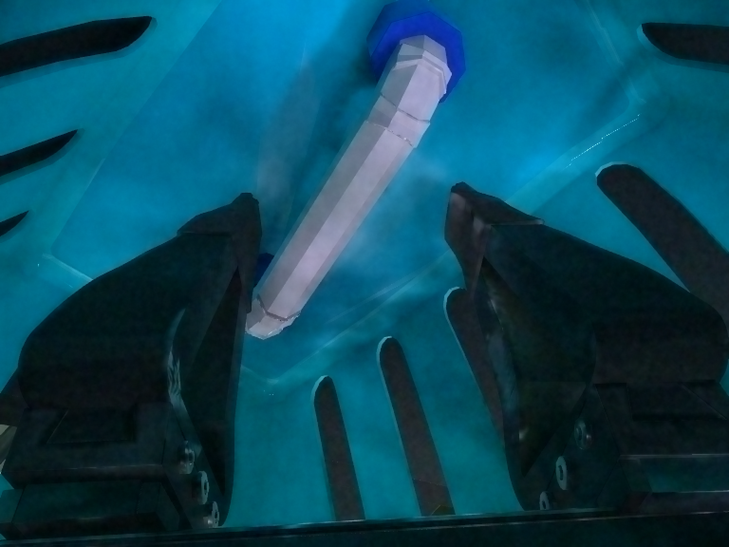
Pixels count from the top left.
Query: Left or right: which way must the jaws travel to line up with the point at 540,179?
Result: Right.
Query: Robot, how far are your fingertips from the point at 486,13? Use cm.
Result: 6.0 centimeters.
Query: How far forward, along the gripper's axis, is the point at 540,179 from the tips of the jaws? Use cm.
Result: 2.2 centimeters.
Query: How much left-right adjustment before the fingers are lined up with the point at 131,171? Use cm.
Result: Left 6.5 centimeters.
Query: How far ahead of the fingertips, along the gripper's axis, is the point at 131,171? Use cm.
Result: 2.0 centimeters.
